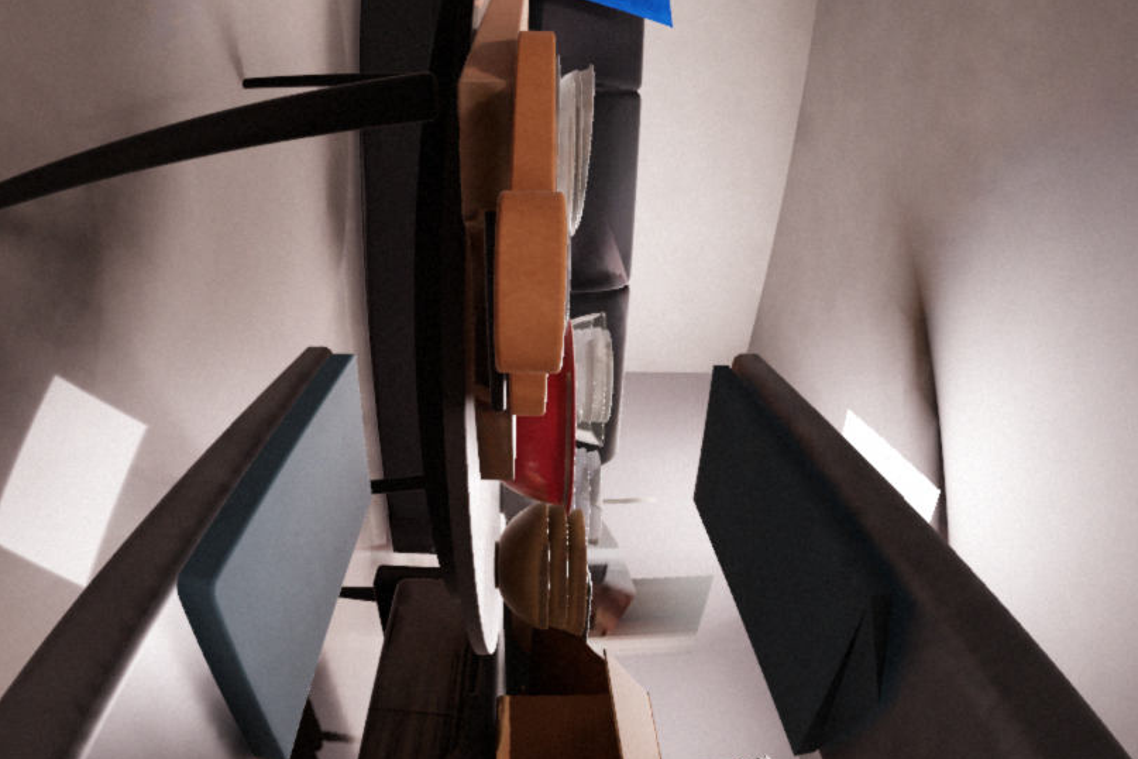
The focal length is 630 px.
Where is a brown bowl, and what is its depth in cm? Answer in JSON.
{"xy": [528, 590], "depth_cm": 55.7}
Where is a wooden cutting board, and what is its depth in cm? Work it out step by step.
Pixel: (525, 349)
Edges: (496, 223), (566, 223)
Apparent size = 566 − 496 = 70 px
Actual size ≈ 1.5 cm
Depth = focal length × actual size ÷ apparent size = 630 × 1.5 ÷ 70 = 13.5 cm
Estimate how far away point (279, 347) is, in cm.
109.9
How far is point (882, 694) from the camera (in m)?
0.038
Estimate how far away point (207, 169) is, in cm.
77.3
